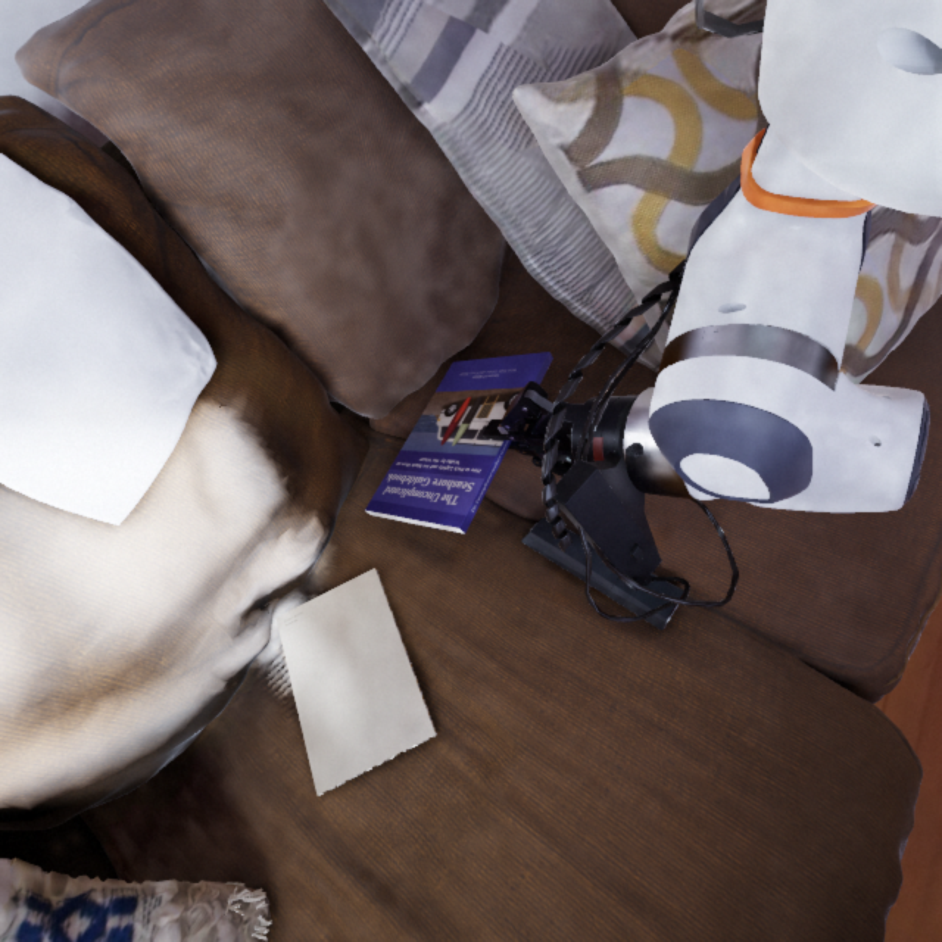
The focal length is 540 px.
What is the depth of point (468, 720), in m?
0.529
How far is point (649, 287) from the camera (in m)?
0.496
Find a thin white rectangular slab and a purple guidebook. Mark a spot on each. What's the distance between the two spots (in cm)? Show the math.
Thin white rectangular slab: pixel (361, 673), depth ≈ 55.6 cm
Purple guidebook: pixel (449, 442), depth ≈ 60.7 cm
Gap in the image plane ≈ 25.5 cm
Depth gap = 60.7 − 55.6 = 5.1 cm
Straight-line distance = √(gap in the image plane² + depth gap²) = √(25.5² + 5.1²) = 26.0 cm
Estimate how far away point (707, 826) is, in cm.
43.8
